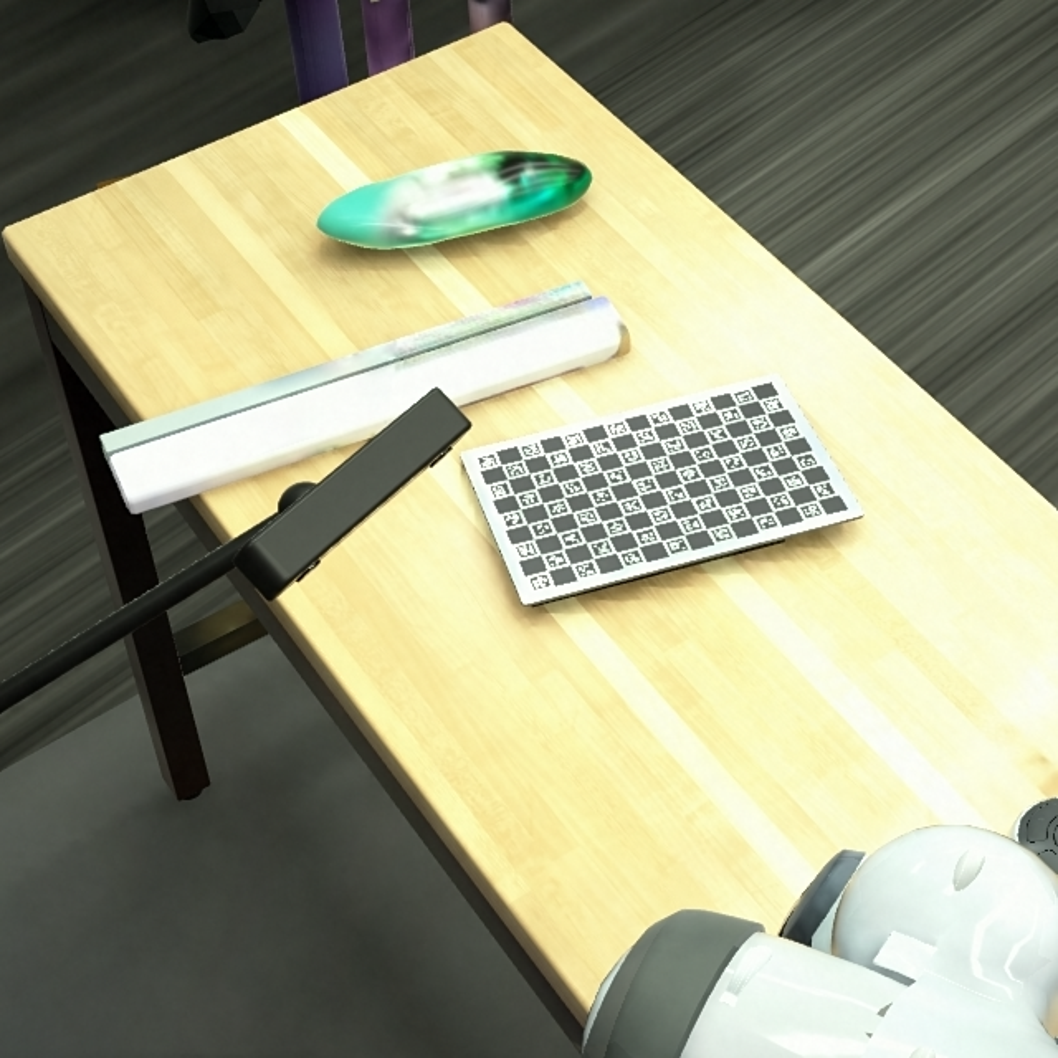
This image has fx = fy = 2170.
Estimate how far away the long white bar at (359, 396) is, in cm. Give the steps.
Real size ≈ 48.2 cm
Edge pixels: (114, 476), (617, 313)
Size in pixels = sqrt((617 - 114)^2 + (476 - 313)^2) = 529 px
Distance = focal length * real size / size in pixels = 2170 * 48.2 / 529 = 197.7 cm
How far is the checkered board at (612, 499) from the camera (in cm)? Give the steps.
Real size ≈ 30.1 cm
Edge pixels: (491, 531), (823, 445)
Size in pixels = sqrt((823 - 491)^2 + (531 - 445)^2) = 343 px
Distance = focal length * real size / size in pixels = 2170 * 30.1 / 343 = 190.4 cm
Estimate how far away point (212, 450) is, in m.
1.914
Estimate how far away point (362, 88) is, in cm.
230.2
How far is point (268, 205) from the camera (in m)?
2.177
